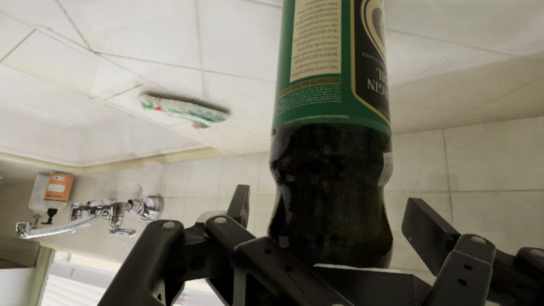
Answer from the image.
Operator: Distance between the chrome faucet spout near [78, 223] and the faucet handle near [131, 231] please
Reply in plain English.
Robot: approx 15.9 centimeters
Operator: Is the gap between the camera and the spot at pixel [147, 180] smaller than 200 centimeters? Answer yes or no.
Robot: yes
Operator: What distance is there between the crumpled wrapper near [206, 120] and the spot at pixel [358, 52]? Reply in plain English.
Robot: My estimate is 28.8 centimeters.
